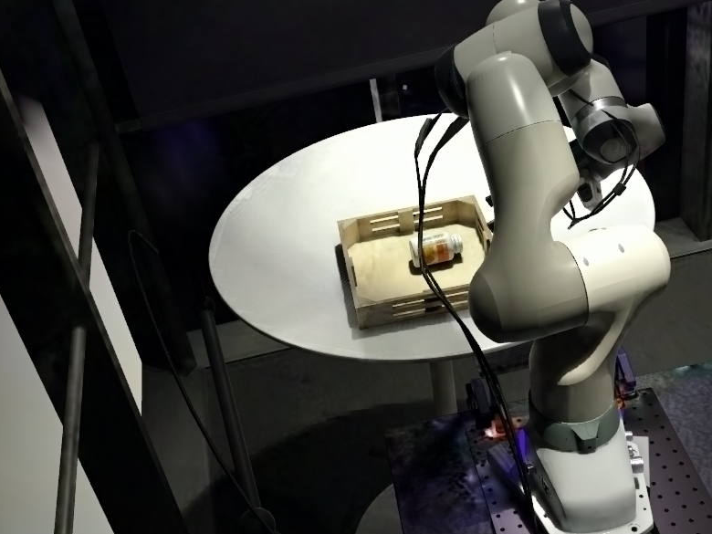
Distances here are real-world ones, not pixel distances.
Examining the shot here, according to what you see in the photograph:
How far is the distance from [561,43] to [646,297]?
0.34 m

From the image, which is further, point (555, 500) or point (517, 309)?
point (555, 500)

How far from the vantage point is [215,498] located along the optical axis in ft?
9.72

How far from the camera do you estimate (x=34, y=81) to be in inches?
113.70

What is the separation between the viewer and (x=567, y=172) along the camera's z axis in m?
1.24

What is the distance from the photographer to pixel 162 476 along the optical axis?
253.5cm

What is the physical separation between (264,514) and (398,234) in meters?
0.87

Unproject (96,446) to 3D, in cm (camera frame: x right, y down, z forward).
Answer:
(-62.4, 43.2, 240.7)

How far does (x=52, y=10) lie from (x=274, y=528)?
1844 millimetres

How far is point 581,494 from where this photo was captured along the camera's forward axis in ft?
4.35

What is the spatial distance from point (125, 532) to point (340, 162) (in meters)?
1.11

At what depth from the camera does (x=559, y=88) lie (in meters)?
1.51

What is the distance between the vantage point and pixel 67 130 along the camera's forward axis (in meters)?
2.94

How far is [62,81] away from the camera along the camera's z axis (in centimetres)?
282.0

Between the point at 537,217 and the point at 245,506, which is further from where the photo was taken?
the point at 245,506

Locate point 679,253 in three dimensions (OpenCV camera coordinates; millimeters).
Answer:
(1126, -47, 3529)

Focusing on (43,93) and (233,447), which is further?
(43,93)
